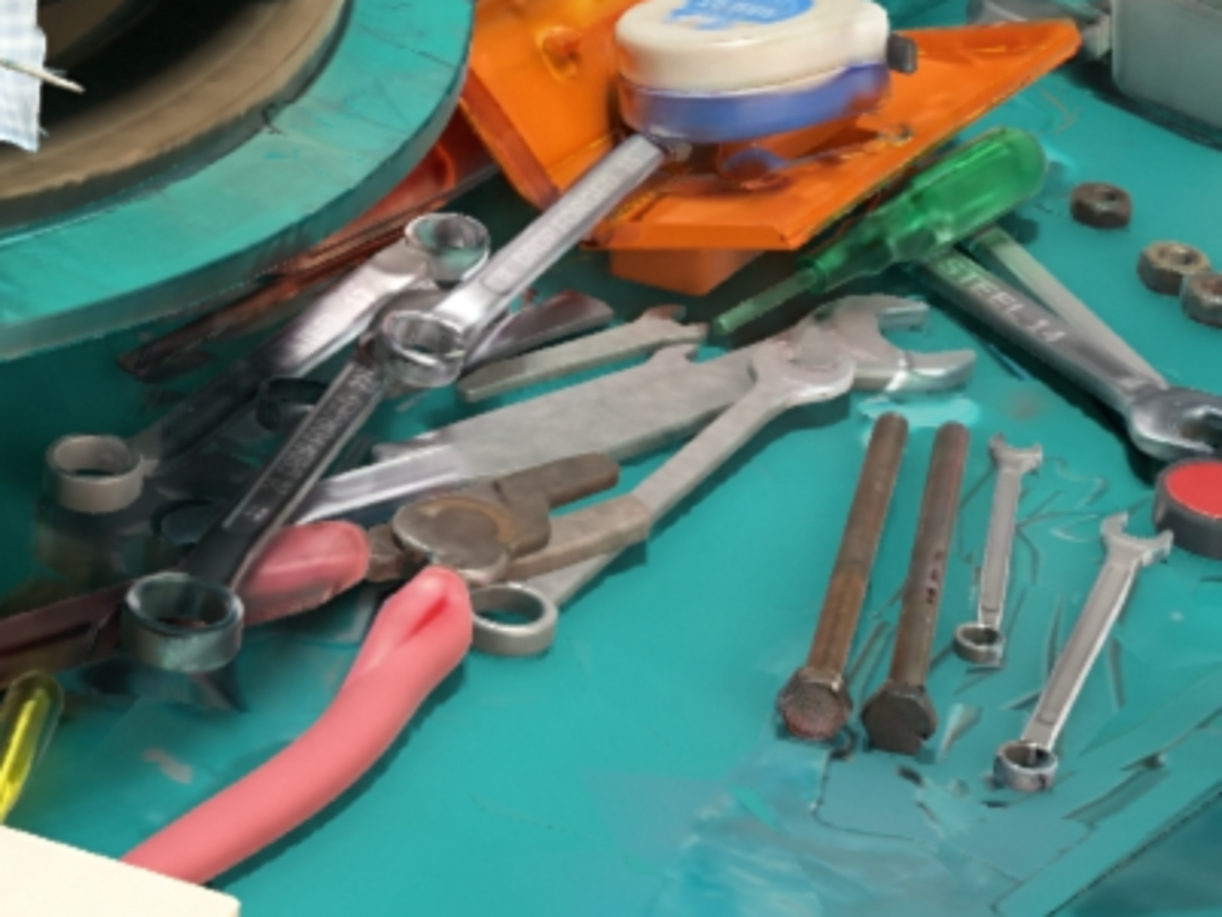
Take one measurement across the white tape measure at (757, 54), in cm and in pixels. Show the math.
Physical span ≈ 7.8 cm
Edge pixels: (618, 64), (916, 44)
Span in pixels = √((916 - 618)² + (64 - 44)²) = 299 px
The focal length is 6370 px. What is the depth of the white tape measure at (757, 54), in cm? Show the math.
Distance = focal length · physical span / span in pixels = 6370 · 7.8 / 299 = 166.2 cm
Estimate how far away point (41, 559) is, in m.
1.512
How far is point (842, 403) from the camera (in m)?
1.619
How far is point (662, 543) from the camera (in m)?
1.545
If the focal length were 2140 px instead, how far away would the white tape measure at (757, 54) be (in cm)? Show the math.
Distance = focal length · physical span / span in pixels = 2140 · 7.8 / 299 = 55.8 cm
